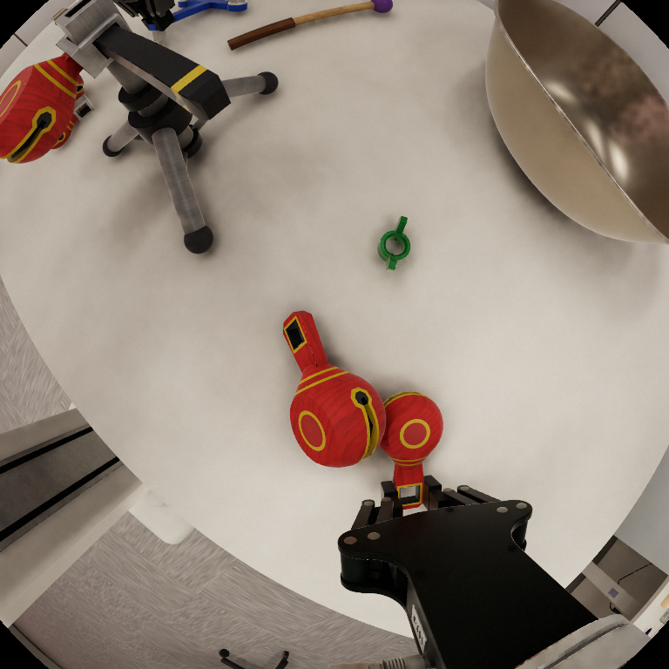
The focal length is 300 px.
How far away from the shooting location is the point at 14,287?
169 mm

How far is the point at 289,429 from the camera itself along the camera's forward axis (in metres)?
0.18

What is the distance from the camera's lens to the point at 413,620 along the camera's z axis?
66 mm

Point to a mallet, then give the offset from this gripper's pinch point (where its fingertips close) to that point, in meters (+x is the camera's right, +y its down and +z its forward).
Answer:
(267, 30), offset (-0.103, -0.357, -0.009)

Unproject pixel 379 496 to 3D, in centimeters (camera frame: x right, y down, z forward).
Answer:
(3.0, 10.9, 18.3)

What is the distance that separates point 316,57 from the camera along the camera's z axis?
173mm

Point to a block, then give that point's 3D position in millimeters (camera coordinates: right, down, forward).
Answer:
(57,131), at (-114, -84, 66)

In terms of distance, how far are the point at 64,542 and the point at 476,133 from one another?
0.62 metres

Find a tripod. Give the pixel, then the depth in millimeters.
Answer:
(169, 142), 126 millimeters

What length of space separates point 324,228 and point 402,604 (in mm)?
196

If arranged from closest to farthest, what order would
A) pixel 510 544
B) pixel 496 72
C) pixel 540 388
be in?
pixel 510 544
pixel 496 72
pixel 540 388

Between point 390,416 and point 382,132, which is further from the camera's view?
point 382,132

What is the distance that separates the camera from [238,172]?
174 millimetres

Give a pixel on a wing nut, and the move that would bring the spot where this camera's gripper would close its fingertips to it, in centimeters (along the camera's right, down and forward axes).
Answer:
(385,255), offset (-1.7, -14.4, -0.2)

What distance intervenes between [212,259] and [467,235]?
165 millimetres

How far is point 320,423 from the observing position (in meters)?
0.14

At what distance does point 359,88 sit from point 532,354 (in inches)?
9.19

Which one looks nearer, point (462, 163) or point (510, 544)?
point (510, 544)

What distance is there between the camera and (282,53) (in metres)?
0.17

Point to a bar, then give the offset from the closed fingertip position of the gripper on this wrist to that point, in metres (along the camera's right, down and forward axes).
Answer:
[145,54], offset (-0.103, -0.183, -0.120)

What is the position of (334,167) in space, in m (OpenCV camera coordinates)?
(0.000, -0.108, 0.176)

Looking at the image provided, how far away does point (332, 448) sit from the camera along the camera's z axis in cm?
13.2
